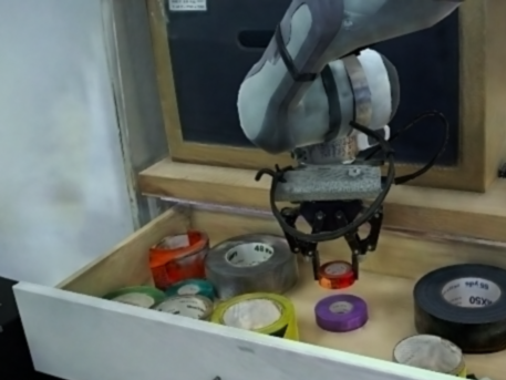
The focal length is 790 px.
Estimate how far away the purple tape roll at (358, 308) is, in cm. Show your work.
Physical span ≈ 7.2 cm
Edge pixels: (315, 316), (367, 310)
Apparent span = √((367 - 315)² + (316 - 310)²) = 52 px
Depth = focal length · physical span / apparent span = 790 · 7.2 / 52 = 109.4 cm
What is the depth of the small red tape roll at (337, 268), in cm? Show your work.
Physical span ≈ 4.6 cm
Edge pixels: (318, 276), (353, 273)
Apparent span = √((353 - 318)² + (276 - 273)²) = 35 px
Depth = focal length · physical span / apparent span = 790 · 4.6 / 35 = 103.8 cm
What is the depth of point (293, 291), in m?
1.191
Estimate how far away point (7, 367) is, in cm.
111.4
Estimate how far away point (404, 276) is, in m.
1.192
